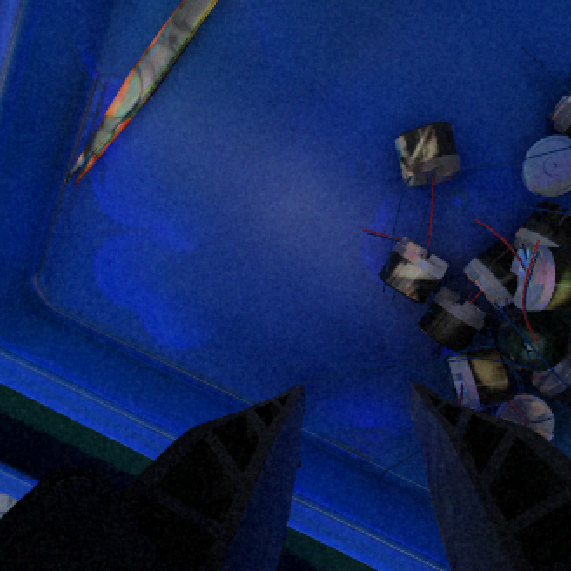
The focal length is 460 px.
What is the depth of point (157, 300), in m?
0.19
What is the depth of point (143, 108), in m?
0.18
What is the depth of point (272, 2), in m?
0.16
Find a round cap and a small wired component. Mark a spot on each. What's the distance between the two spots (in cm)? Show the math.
Round cap: at (550, 173), depth ≈ 15.9 cm
Small wired component: at (533, 326), depth ≈ 14.8 cm
Offset across the image ≈ 5.3 cm
Depth offset = 15.9 − 14.8 = 1.1 cm
Total distance = √(offset across the image² + depth offset²) = √(5.3² + 1.1²) = 5.4 cm
